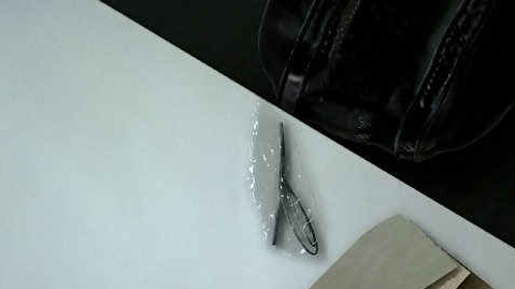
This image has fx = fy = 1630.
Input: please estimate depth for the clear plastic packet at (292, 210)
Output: ~183cm.
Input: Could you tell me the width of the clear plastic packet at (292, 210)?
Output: ~7cm.
